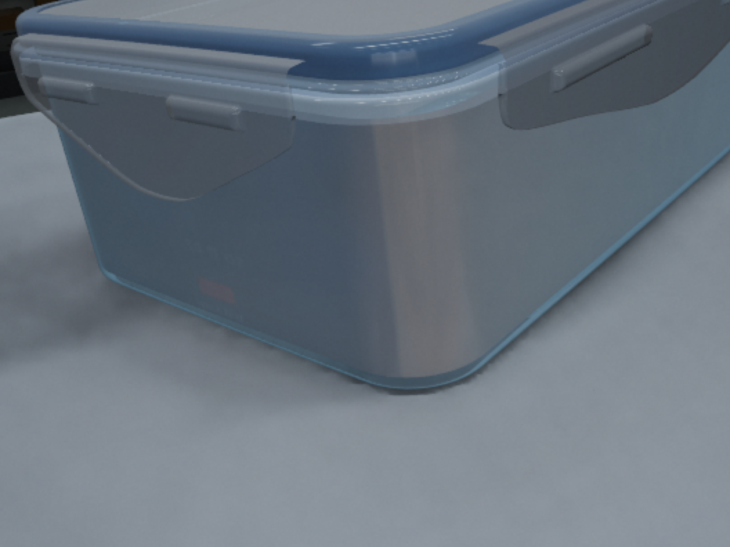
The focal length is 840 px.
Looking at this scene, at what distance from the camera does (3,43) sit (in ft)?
1.44

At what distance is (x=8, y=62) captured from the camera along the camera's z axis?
422 millimetres

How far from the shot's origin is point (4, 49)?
42.4cm

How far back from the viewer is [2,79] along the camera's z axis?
1.373 feet

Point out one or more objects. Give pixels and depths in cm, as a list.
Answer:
- blue rimmed clip lid (231, 60): 13.6 cm

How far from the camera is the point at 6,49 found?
16.67 inches

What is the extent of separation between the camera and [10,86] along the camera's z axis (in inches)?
16.59

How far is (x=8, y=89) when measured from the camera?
42.2 centimetres

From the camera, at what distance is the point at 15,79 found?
0.42m
